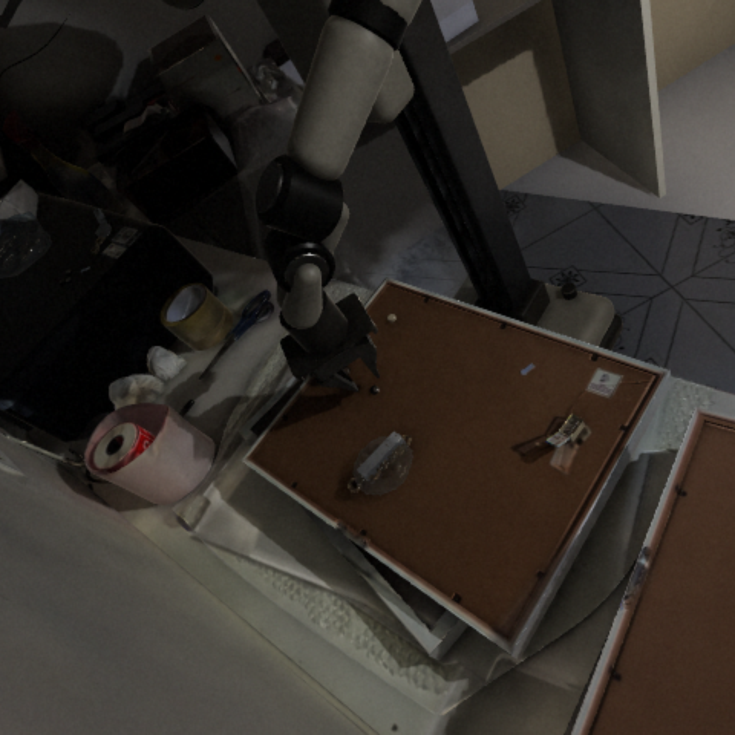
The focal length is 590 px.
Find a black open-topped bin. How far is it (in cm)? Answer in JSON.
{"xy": [153, 193], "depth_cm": 127.0}
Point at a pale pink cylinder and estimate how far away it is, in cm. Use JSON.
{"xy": [146, 437], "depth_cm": 78.5}
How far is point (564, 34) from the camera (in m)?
1.910
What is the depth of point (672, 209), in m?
1.908
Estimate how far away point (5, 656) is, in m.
0.291
